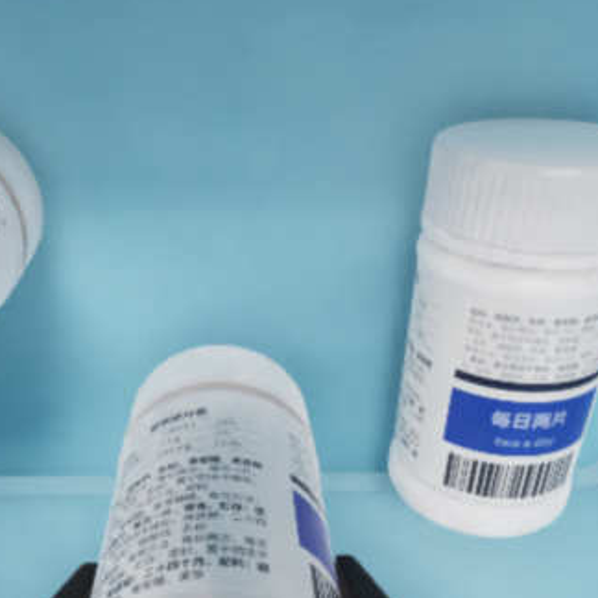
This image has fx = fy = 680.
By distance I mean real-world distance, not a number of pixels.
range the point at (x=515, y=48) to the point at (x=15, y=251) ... 4.5 inches
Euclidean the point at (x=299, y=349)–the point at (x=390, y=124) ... 2.4 inches
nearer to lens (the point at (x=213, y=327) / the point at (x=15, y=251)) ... The point at (x=15, y=251)
